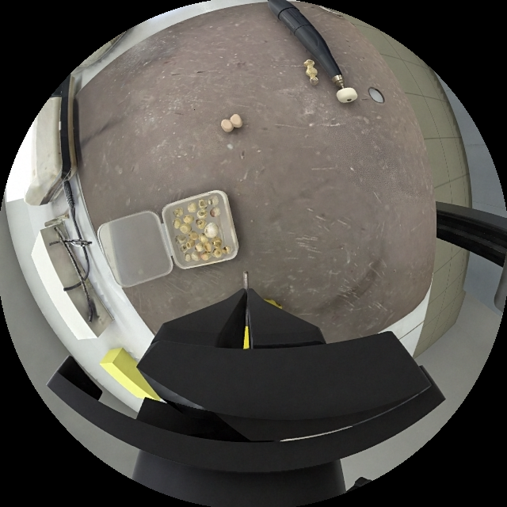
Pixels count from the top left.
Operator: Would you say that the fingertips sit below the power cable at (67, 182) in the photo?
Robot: Yes.
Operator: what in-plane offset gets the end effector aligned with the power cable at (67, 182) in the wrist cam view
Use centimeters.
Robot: Left by 23.4 cm and up by 11.2 cm.
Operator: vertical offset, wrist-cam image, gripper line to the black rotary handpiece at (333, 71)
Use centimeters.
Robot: Up by 19.9 cm.
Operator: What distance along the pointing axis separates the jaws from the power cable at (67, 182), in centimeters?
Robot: 4.4 cm.
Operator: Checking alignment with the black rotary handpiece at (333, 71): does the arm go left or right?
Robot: Right.
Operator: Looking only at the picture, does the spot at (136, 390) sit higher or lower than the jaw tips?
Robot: Lower.
